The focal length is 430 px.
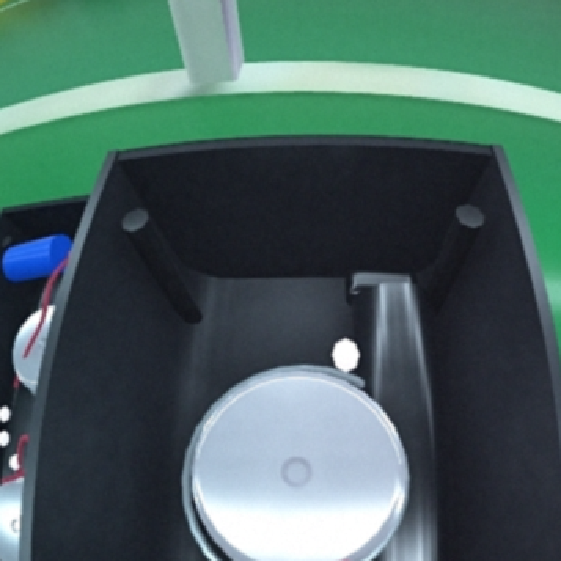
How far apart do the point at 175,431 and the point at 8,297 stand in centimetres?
15.3

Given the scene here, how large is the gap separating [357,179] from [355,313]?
3.8cm

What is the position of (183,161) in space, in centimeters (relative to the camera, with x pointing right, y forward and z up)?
(-2.3, 9.9, 2.8)

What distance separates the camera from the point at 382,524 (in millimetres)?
67

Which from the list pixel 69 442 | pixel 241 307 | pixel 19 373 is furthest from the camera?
pixel 19 373

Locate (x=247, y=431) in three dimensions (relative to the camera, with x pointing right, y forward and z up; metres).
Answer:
(-0.007, 0.079, -0.028)

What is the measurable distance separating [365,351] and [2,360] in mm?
191

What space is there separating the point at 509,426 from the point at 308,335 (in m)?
0.069

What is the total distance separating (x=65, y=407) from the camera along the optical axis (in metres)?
0.072

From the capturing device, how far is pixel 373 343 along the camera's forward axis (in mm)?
109

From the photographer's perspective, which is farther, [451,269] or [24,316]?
[24,316]

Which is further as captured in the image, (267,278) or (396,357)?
(267,278)

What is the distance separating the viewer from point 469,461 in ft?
0.294

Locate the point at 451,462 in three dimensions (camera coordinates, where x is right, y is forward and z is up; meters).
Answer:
(0.044, 0.098, -0.046)

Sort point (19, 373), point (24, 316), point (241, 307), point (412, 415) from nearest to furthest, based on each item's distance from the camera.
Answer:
point (412, 415) → point (241, 307) → point (19, 373) → point (24, 316)

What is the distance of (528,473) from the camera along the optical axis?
62 mm

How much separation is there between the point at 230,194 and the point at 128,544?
8.8 centimetres

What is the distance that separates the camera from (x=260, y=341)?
131 millimetres

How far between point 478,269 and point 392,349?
3.0 centimetres

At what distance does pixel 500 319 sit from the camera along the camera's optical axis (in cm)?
8.2

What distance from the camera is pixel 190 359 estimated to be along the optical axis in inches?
4.98

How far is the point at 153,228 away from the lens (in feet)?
0.314

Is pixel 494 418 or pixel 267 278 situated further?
pixel 267 278
